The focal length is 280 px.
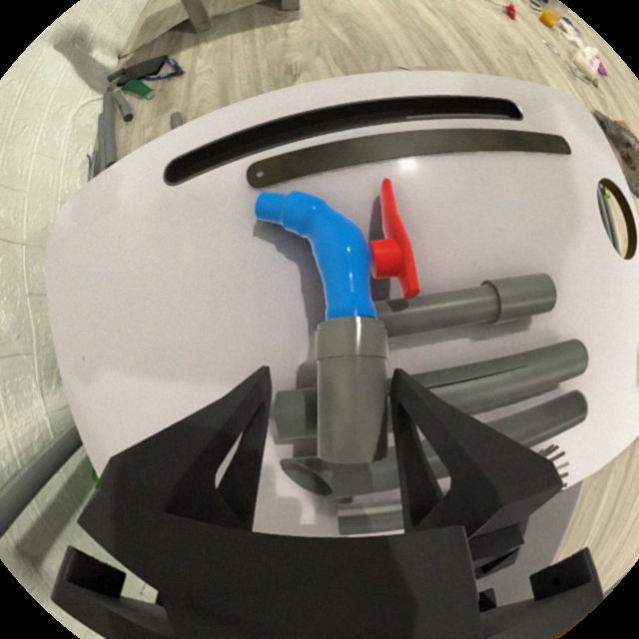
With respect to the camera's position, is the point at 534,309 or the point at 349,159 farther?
the point at 349,159

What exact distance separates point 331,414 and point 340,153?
152 mm

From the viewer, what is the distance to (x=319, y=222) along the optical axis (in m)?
0.13

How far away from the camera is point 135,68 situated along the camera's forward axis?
42.0 cm

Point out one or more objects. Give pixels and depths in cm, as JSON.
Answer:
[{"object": "dark gray pipe", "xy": [46, 462], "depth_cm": 19.6}, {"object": "dark flat blade", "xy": [477, 142], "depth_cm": 14.9}]

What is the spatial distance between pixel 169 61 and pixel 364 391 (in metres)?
0.87

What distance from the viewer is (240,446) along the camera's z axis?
3.61 inches

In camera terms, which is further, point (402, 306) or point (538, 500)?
point (402, 306)

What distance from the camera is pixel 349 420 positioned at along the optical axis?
0.10 metres

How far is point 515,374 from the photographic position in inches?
5.03

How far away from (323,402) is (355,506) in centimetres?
9.9

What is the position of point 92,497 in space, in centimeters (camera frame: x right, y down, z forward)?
(-4.3, 3.4, 3.2)

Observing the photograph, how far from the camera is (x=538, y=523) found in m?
0.22

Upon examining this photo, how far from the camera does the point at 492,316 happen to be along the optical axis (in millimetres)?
134

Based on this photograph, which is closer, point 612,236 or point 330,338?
point 330,338

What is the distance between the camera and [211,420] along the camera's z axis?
0.06 meters

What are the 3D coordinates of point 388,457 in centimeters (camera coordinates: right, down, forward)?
(3.9, 7.7, 13.7)
